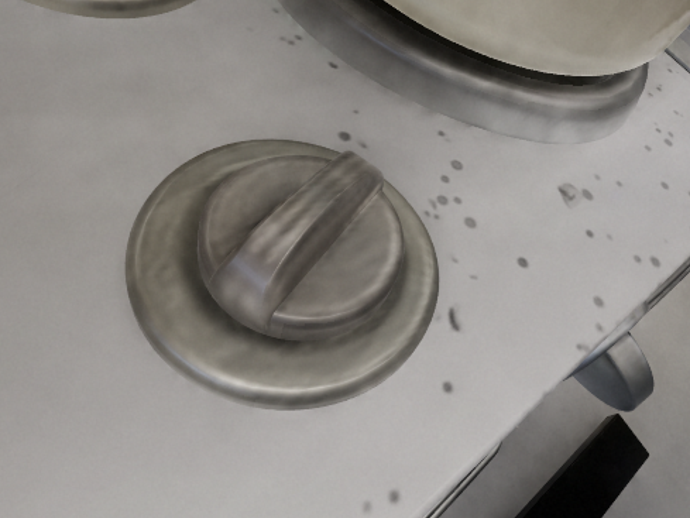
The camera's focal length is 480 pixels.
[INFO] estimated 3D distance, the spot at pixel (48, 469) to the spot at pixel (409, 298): 55 mm.
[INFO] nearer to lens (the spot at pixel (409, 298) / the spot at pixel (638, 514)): The spot at pixel (409, 298).
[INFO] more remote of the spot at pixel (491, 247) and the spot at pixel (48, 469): The spot at pixel (491, 247).
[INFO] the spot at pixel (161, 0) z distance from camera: 111 mm.
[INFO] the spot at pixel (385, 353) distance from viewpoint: 81 mm.
